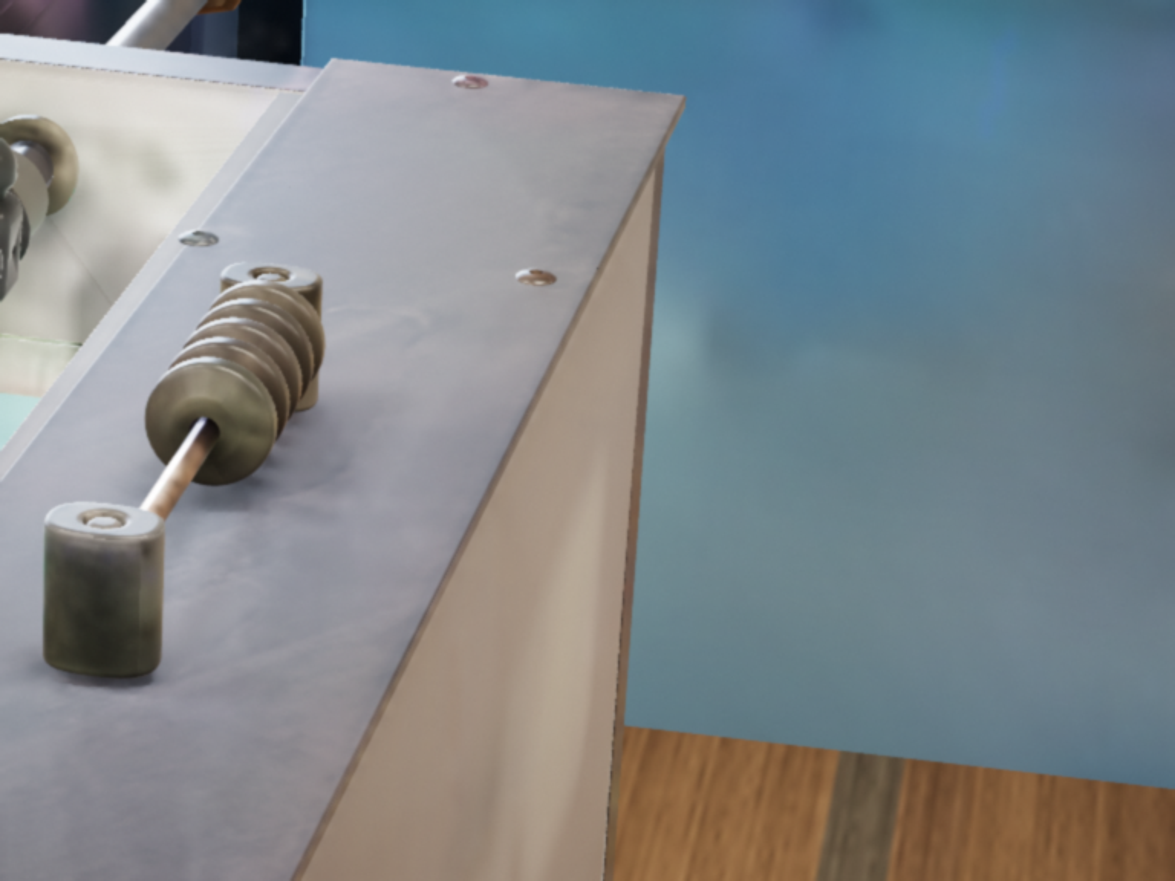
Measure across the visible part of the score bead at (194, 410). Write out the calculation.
Physical size ≈ 3.1 cm
Edge pixels: (154, 387), (268, 454)
Size in the image = √((268 − 154)² + (454 − 387)²) = 132 px
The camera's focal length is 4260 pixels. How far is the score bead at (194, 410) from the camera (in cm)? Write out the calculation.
Distance = focal length × physical size / size in the image = 4260 × 3.1 / 132 = 100.0 cm
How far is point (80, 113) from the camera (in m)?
1.314
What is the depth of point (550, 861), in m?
1.240
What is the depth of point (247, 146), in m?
1.250
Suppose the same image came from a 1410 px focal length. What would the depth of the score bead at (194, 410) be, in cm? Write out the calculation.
Distance = focal length × physical size / size in the image = 1410 × 3.1 / 132 = 33.1 cm
